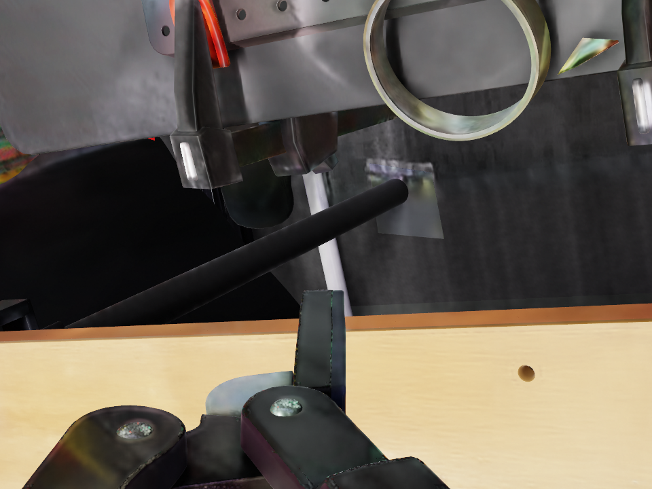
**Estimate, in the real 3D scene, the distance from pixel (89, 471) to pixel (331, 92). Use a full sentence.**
In the real scene, pixel (89, 471) and pixel (331, 92) are separated by 42 cm, point to point.

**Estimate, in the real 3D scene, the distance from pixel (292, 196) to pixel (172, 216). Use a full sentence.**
In the real scene, pixel (292, 196) and pixel (172, 216) are separated by 17 cm, point to point.

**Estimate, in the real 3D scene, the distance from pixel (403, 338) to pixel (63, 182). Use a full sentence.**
In the real scene, pixel (403, 338) and pixel (63, 182) are separated by 85 cm, point to point.

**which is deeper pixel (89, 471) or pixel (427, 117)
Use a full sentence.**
Depth comparison of pixel (89, 471) and pixel (427, 117): the farther is pixel (427, 117).

